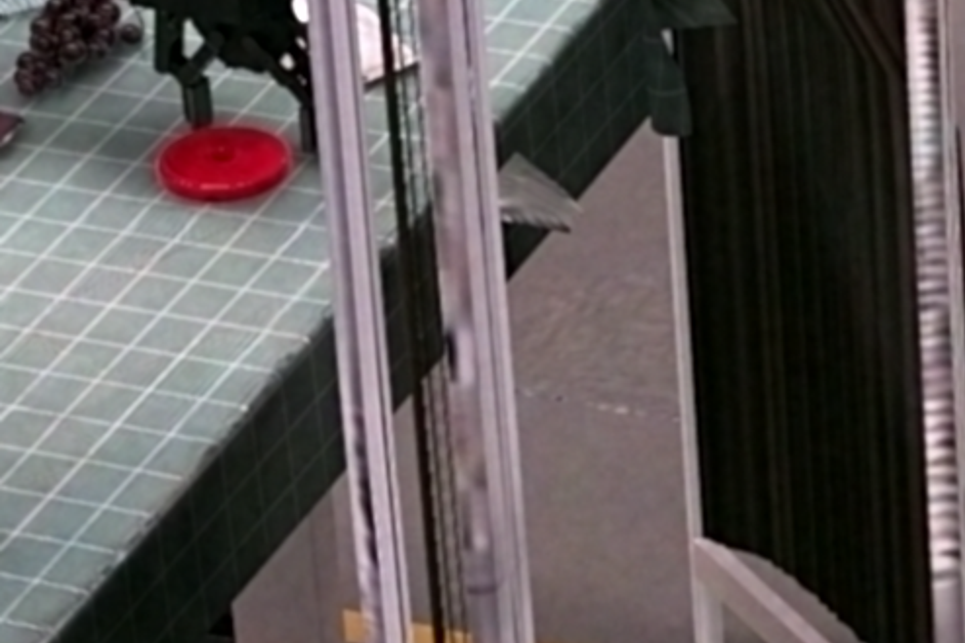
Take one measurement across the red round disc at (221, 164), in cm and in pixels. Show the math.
Real size ≈ 9.6 cm
Endpoints: (156, 164), (291, 164)
Apparent size = 291 - 156 = 135 px
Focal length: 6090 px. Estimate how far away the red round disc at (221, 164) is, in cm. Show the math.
Distance from the camera = focal length * real size / apparent size = 6090 * 9.6 / 135 = 433.1 cm
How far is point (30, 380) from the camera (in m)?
4.112
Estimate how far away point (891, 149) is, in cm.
459.3
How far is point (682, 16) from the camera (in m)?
4.726
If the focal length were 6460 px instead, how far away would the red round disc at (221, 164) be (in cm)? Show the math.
Distance from the camera = focal length * real size / apparent size = 6460 * 9.6 / 135 = 459.4 cm
